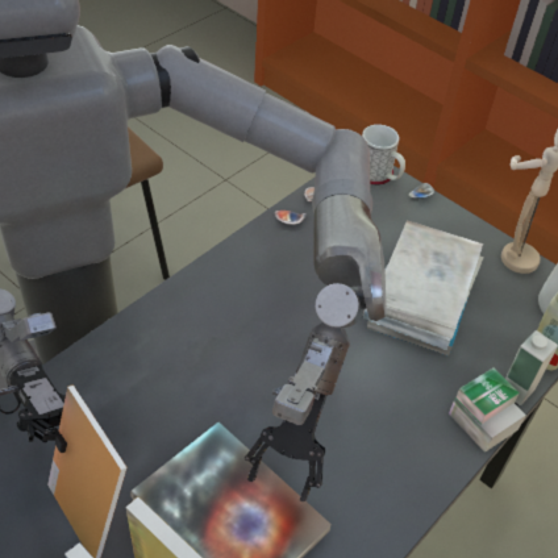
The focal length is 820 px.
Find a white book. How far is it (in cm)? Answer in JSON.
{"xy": [412, 295], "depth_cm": 147.0}
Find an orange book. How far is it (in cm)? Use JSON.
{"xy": [92, 500], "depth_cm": 110.3}
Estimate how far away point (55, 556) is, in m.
1.190
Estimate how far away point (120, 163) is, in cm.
126.8
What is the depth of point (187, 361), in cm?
143.4
